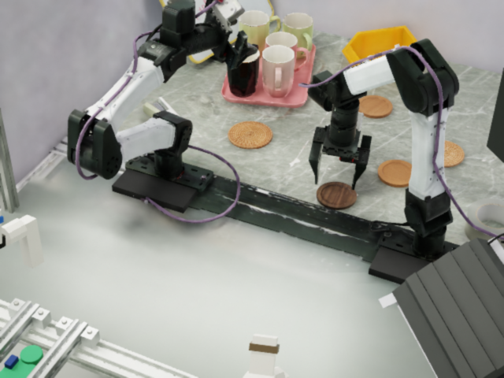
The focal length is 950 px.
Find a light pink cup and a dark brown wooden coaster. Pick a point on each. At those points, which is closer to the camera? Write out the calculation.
Light pink cup: pixel (279, 61), depth ≈ 243.1 cm
Dark brown wooden coaster: pixel (343, 198), depth ≈ 212.1 cm
Comparison: 212.1 < 243.1
Answer: dark brown wooden coaster
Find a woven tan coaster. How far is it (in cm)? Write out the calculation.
Pixel: (238, 138)
Edges: (227, 135), (273, 135)
Span in the image = 273 − 227 = 46 px
True span ≈ 11.0 cm
Distance = focal length × true span / span in the image = 950 × 11.0 / 46 = 227.2 cm
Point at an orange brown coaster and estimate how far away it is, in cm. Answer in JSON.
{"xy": [391, 168], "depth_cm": 220.3}
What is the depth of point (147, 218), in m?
2.074
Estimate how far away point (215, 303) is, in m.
1.889
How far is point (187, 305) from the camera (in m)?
1.887
